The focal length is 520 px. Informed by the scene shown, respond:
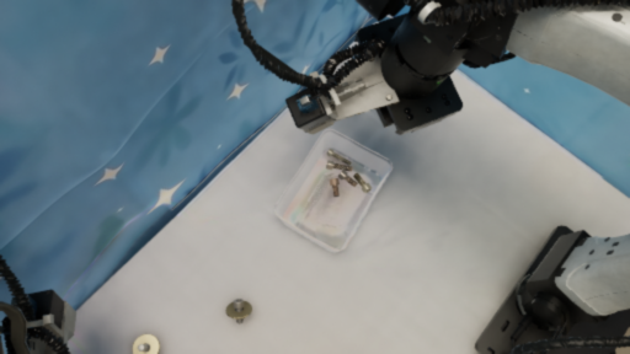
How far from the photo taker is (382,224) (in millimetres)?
698

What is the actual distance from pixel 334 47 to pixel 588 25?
0.522 meters

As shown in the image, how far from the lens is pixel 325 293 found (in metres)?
0.666

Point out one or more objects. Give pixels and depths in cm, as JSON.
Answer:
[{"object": "small clear plastic container", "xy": [335, 231], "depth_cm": 69.0}, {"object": "washer", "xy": [231, 312], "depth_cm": 63.8}]

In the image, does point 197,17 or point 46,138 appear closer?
point 46,138

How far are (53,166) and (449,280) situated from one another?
0.483 m

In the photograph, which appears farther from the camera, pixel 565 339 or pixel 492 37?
pixel 565 339

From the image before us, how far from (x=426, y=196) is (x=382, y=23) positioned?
0.991ft

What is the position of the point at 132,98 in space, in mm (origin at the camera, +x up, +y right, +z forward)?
(65, -151, 434)

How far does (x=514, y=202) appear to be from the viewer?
713 millimetres

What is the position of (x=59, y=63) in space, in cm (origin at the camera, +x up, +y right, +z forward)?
(7.2, -16.2, 33.3)

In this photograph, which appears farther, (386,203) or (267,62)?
(386,203)

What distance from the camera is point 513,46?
1.026 feet

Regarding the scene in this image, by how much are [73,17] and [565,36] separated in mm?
285

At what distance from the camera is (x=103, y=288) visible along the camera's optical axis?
66.1 centimetres

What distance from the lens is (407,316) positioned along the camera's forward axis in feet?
2.163

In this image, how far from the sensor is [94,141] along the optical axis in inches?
16.58

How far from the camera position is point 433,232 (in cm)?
69.6
